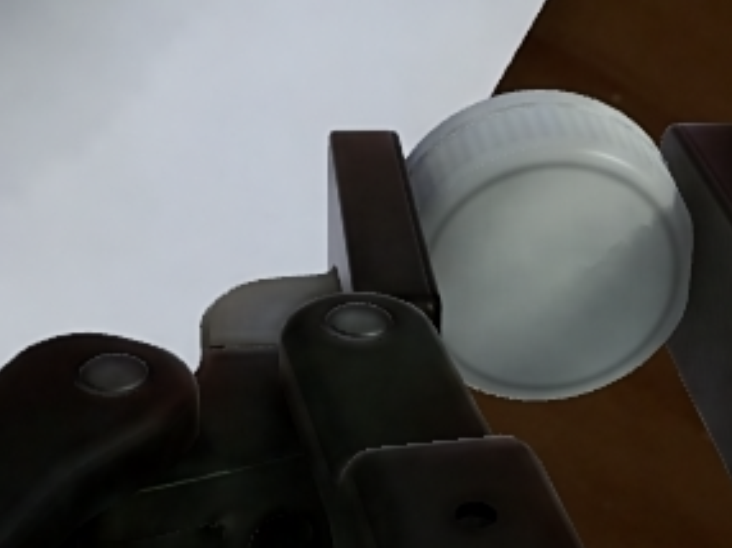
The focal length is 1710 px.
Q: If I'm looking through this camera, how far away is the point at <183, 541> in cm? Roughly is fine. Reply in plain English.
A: Depth: 12 cm.
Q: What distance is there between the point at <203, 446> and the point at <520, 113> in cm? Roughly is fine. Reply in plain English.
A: About 5 cm, straight-line.
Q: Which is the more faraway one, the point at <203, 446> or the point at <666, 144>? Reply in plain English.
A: The point at <666, 144> is farther.
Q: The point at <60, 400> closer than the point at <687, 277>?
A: Yes
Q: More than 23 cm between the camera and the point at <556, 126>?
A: No
